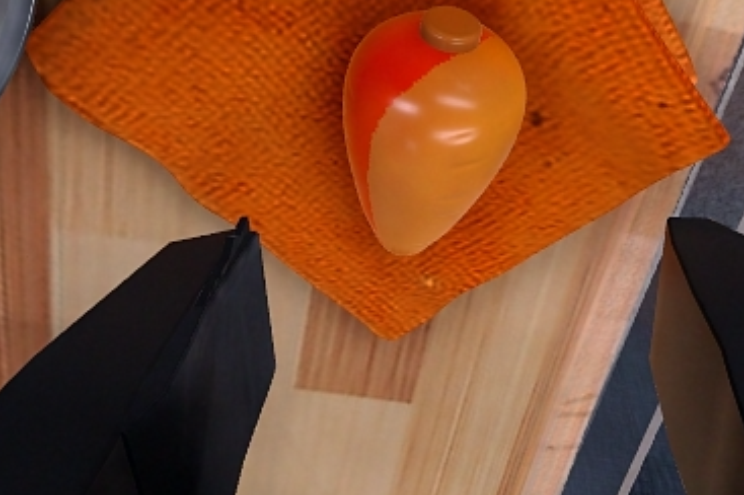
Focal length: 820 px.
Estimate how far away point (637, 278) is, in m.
0.203
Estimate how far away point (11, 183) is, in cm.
18.1
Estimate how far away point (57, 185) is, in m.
0.182
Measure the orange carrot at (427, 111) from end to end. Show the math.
Real size ≈ 3.8 cm
Edges: (354, 185), (501, 38)
Size in the image = √((501 - 354)² + (185 - 38)²) = 208 px
